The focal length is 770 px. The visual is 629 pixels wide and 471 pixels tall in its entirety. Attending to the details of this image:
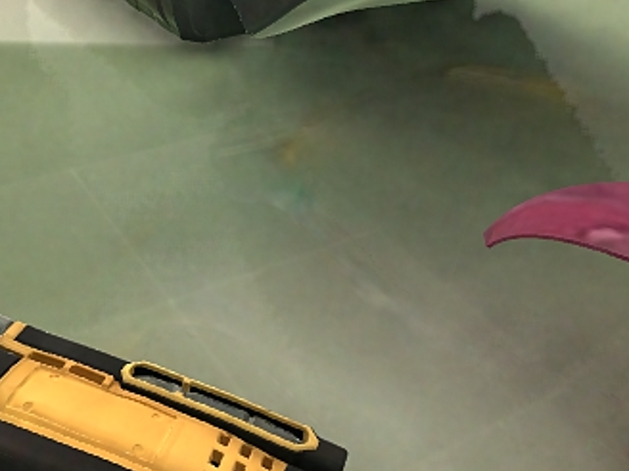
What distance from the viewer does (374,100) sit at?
0.447 metres

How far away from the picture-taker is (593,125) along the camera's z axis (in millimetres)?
452

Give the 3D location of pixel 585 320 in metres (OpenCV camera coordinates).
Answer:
(0.104, 0.033, 0.317)

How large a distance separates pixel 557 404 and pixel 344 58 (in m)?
0.277

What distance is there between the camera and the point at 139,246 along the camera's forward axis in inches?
12.49

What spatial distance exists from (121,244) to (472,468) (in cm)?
16.1

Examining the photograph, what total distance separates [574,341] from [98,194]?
20.7cm

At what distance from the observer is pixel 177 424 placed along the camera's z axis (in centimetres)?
18.8

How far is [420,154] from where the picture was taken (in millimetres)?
405

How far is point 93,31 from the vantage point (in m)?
0.482

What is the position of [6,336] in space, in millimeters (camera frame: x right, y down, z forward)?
(-84, 28, 201)

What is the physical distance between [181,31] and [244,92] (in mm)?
73

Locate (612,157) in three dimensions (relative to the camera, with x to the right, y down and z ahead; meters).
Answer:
(0.152, -0.040, 0.424)

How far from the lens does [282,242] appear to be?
0.332 metres

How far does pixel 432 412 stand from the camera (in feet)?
0.881

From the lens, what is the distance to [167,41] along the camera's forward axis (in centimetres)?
48.2

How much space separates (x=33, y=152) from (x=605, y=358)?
0.266 meters

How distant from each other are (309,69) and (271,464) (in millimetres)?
319
